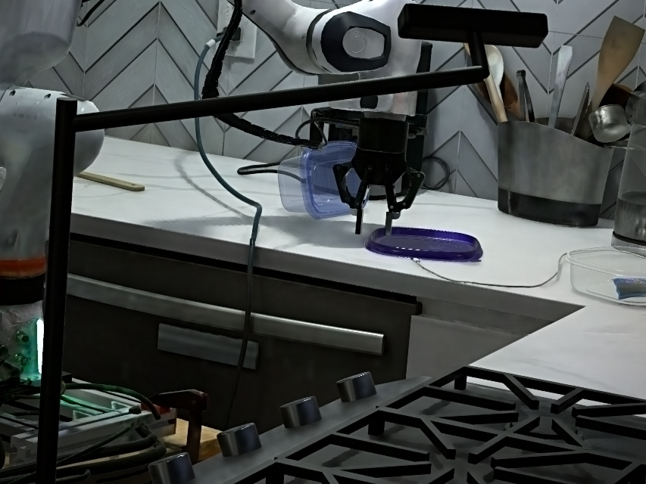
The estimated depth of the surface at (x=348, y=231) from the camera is 11.7 feet.
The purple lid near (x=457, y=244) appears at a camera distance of 11.5 feet.
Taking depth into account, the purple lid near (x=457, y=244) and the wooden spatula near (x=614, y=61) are 1.4 feet apart.
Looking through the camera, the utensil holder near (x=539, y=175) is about 12.3 feet away.
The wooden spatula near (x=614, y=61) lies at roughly 12.2 feet from the camera.
